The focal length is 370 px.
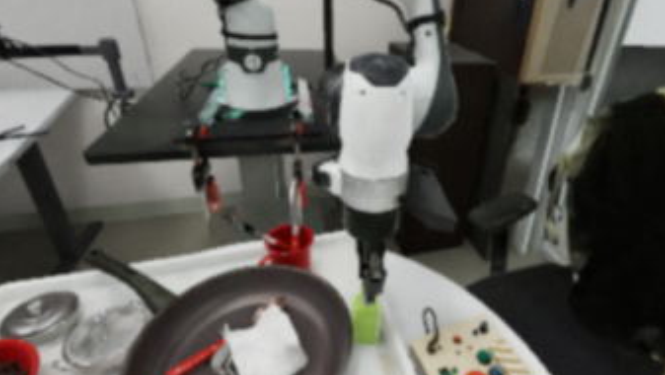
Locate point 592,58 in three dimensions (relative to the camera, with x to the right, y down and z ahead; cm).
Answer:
(105.3, -51.8, 127.4)

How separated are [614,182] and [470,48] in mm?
1010

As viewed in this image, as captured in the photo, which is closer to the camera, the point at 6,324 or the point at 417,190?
the point at 417,190

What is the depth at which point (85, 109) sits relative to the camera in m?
1.891

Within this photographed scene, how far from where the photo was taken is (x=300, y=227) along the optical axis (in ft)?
2.532

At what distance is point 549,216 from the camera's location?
0.966m

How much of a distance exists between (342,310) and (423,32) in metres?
0.448

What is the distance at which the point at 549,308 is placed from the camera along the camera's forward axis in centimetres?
97.4

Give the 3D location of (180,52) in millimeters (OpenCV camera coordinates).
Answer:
(-669, -640, 1799)

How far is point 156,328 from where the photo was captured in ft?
2.071

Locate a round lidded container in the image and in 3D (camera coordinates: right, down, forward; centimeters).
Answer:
[103,328], at (-32.5, 20.4, 63.3)

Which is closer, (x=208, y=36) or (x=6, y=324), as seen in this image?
(x=6, y=324)

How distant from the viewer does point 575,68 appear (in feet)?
4.101

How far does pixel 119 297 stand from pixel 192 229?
1.400 metres

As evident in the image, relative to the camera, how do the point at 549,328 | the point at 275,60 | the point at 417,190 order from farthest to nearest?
the point at 549,328
the point at 275,60
the point at 417,190

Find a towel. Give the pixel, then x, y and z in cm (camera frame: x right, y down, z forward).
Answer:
[277, 338], at (-6.8, 21.5, 57.5)

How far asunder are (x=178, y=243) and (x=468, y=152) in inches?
58.86

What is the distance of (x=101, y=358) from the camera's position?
60.6 centimetres

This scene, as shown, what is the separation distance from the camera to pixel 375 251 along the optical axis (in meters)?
0.494
